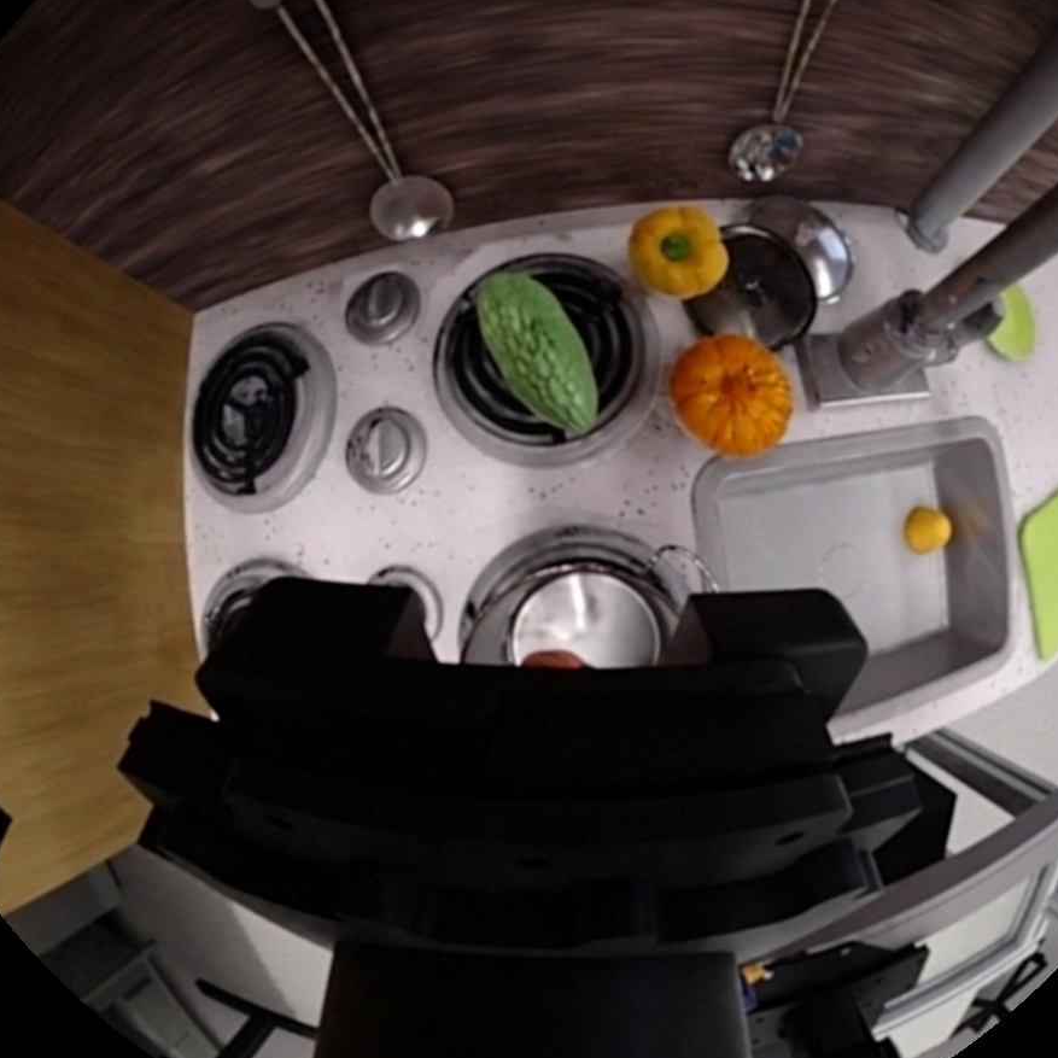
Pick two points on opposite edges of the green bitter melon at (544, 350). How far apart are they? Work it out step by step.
Physical size ~ 4.0 cm
Edges: (503, 373), (577, 333)
Size in the image = sqrt((577 - 503)**2 + (373 - 333)**2) = 84 px
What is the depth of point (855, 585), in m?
0.30
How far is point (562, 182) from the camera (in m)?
0.25
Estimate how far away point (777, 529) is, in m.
0.32
